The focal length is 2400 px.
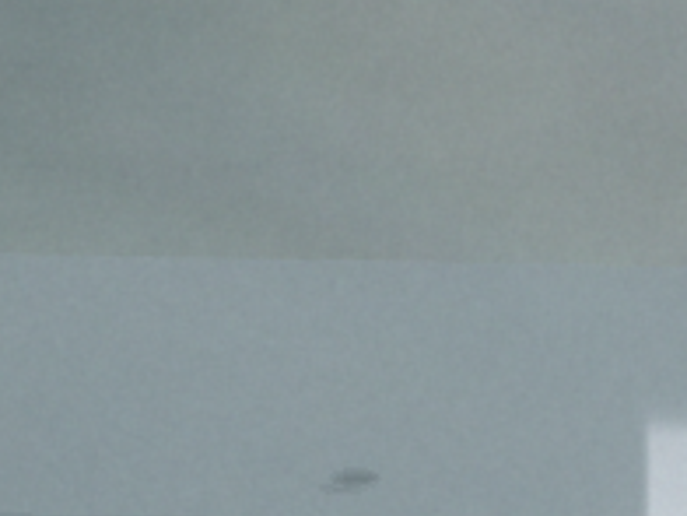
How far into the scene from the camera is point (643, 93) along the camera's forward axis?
0.223 m

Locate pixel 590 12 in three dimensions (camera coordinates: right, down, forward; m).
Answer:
(0.022, -0.022, 0.212)

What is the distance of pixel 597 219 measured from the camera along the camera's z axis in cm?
24.5

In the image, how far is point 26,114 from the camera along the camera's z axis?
0.761ft

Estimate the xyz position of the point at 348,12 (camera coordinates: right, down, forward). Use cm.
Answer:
(0.0, -2.2, 21.4)

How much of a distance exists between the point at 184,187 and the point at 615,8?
0.175 feet

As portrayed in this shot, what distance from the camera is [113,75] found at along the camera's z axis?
0.225 metres

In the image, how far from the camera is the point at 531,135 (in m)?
0.231

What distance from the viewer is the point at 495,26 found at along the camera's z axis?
21.4cm

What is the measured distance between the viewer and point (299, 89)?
0.225m

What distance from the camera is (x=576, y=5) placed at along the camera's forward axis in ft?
0.692

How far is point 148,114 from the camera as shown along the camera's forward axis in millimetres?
231

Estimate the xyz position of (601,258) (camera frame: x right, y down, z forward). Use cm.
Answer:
(2.7, 0.0, 25.2)
